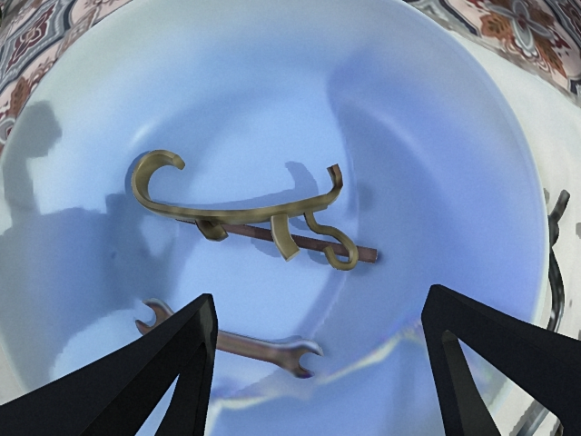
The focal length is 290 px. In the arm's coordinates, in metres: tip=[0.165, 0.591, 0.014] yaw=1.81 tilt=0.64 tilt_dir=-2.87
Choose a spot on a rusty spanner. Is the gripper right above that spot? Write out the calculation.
Rusty spanner: pixel (266, 352)
Where the gripper would land: (309, 290)
Gap right in the picture ≈ -0.027 m
Gap up in the picture ≈ -0.041 m
Picture right, in the arm's axes = (cos(yaw), sin(yaw)) = (cos(1.81), sin(1.81)) = (-0.237, 0.972)
Picture up, in the arm's axes = (-sin(yaw), cos(yaw)) = (-0.972, -0.237)
Move = gap right × picture right + gap up × picture up = -0.027 × (-0.237, 0.972) + (-0.041) × (-0.972, -0.237) = (0.046, -0.017) m
Goal = tip + move = (0.165, 0.591) + (0.046, -0.017) = (0.211, 0.574) m
Distance to move = √(0.046² + (-0.017)²) = 0.049 m
Lined up (within 0.02 m)? 0.049 ≥ 0.02, so no
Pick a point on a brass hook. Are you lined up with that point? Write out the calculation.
Brass hook: pixel (154, 158)
Where the gripper would land: (309, 290)
Gap right in the picture ≈ -0.107 m
Gap up in the picture ≈ 0.088 m
Picture right, in the arm's axes = (cos(yaw), sin(yaw)) = (cos(1.81), sin(1.81)) = (-0.237, 0.972)
Picture up, in the arm's axes = (-sin(yaw), cos(yaw)) = (-0.972, -0.237)
Move = gap right × picture right + gap up × picture up = -0.107 × (-0.237, 0.972) + 0.088 × (-0.972, -0.237) = (-0.060, -0.125) m
Goal = tip + move = (0.165, 0.591) + (-0.060, -0.125) = (0.105, 0.466) m
Distance to move = √((-0.060)² + (-0.125)²) = 0.139 m
Lined up (within 0.02 m)? 0.139 ≥ 0.02, so no
